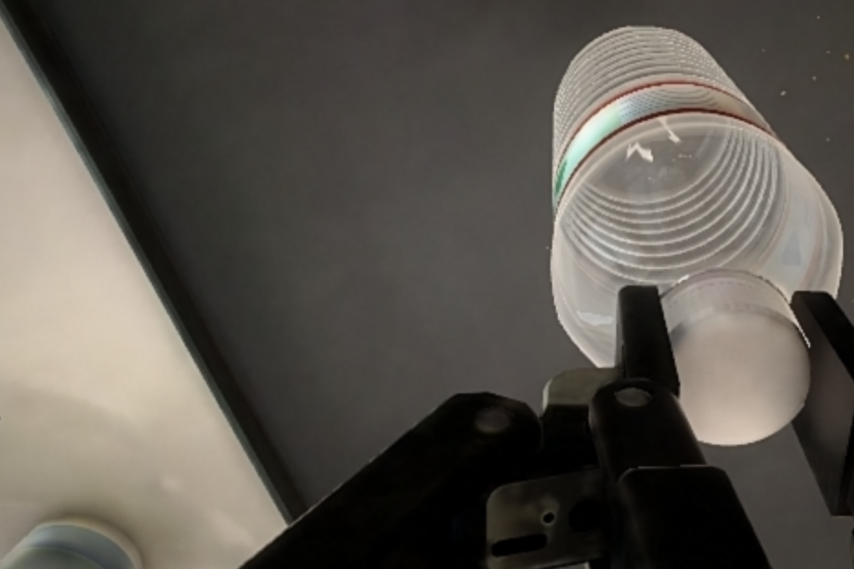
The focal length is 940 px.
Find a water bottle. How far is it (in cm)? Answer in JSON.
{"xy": [670, 116], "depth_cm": 20.0}
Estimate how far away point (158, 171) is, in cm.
40.2
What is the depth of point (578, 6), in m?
0.377
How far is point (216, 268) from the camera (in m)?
0.420
